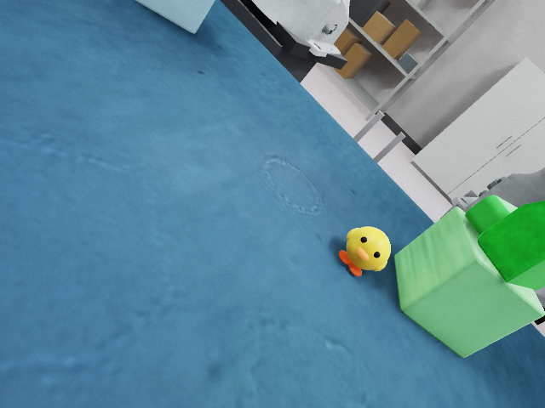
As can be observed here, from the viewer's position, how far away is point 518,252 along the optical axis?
0.26 meters

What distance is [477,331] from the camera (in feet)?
0.97

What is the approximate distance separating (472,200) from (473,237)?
371 mm

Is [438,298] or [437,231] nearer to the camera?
[438,298]

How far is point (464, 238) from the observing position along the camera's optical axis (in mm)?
288

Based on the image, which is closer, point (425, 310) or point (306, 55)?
point (425, 310)

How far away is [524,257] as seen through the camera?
0.26 m

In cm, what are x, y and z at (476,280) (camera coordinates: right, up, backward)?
(13.9, -5.2, -27.3)

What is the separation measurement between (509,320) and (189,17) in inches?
15.18

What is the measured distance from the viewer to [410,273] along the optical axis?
0.32m

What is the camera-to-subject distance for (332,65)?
0.74 metres

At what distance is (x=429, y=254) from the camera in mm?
312

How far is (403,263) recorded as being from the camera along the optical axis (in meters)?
0.34

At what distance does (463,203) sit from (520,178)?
7.8 cm

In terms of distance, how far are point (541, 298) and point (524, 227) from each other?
311 millimetres

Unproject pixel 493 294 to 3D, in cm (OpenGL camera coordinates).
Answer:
(15.2, -6.2, -27.6)

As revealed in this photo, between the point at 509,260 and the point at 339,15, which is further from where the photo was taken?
the point at 339,15
